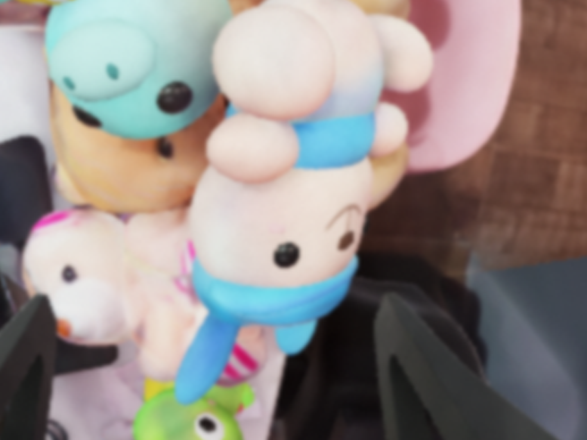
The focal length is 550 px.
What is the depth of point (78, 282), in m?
0.358
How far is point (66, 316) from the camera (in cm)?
35.5
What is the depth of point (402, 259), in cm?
137.4
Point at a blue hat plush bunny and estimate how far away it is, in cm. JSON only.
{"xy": [264, 205], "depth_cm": 23.0}
